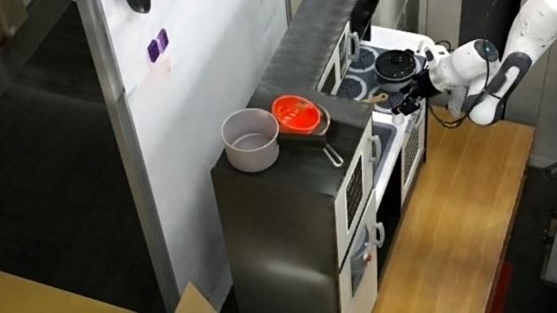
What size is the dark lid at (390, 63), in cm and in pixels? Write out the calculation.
True size ~ 12.0 cm
Endpoints: (374, 63), (416, 63)
Apparent size = 416 - 374 = 42 px
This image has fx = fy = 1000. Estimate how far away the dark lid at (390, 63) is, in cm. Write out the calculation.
Depth = focal length * true size / apparent size = 1000 * 12.0 / 42 = 285.7 cm
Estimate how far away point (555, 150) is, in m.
3.69
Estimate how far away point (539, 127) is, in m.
3.63
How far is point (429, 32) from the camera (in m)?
3.47
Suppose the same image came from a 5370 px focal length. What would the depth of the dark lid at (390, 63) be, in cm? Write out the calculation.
Depth = focal length * true size / apparent size = 5370 * 12.0 / 42 = 1534.3 cm
